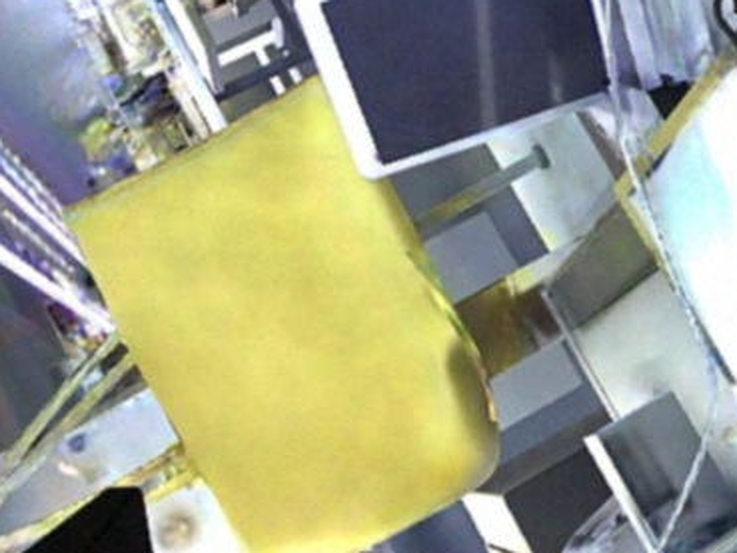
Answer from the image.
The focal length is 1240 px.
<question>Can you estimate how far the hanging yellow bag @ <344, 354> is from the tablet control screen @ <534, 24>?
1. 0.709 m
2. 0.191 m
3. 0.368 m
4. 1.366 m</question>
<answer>3.</answer>
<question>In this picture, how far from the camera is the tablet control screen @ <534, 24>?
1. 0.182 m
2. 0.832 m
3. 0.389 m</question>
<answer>2.</answer>
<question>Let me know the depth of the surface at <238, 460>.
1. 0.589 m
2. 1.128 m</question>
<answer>2.</answer>
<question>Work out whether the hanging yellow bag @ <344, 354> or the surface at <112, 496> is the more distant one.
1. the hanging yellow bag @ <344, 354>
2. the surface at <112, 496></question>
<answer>1.</answer>
